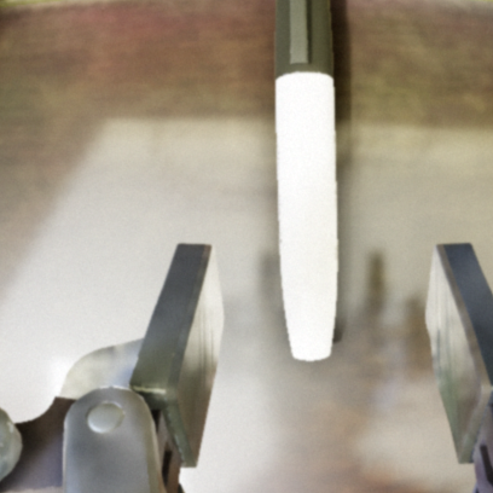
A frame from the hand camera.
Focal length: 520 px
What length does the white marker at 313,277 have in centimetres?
8.5 cm.
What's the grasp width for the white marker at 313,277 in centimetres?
1.7 cm.
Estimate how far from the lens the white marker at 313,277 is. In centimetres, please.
14.6 cm.
